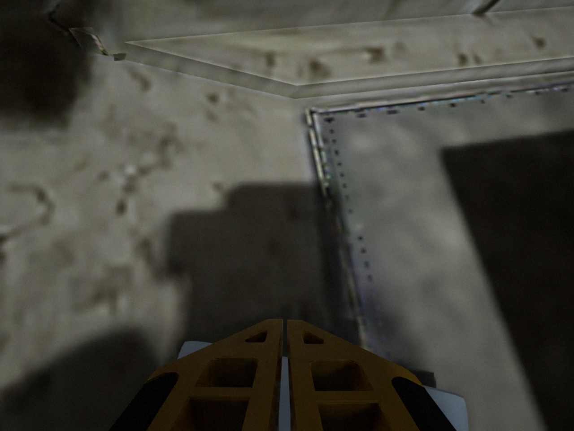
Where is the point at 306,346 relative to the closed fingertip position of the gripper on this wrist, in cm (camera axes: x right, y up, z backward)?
(0.6, 0.4, 1.9)

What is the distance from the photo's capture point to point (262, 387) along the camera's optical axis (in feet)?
0.179

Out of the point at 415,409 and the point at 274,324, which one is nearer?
the point at 415,409

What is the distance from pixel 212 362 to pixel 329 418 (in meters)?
0.027

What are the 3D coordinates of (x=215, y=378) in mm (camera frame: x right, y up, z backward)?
(-17, -38, -65)

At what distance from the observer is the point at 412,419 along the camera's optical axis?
0.047 meters

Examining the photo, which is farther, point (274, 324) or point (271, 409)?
point (274, 324)

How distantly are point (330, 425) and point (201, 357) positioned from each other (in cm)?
3.0

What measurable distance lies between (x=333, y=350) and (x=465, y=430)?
44 millimetres

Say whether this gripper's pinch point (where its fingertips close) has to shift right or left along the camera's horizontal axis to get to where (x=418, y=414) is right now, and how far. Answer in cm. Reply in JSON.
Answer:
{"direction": "right", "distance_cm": 2.3}

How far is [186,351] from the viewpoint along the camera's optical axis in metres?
0.084

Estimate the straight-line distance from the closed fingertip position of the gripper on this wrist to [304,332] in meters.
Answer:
0.014

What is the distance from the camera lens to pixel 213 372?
64mm

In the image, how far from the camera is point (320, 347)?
2.68 inches

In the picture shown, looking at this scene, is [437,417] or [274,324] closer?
[437,417]

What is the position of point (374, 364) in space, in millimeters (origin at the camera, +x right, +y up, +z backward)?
(19, -32, -61)

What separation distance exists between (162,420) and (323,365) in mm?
34

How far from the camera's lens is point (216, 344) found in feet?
0.227

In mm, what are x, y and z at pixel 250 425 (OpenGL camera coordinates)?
(-6, -34, -46)

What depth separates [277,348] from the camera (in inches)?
2.67

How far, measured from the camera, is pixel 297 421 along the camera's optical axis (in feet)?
0.153

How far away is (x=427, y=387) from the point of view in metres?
0.080

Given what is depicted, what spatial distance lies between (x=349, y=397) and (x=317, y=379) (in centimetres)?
1.6
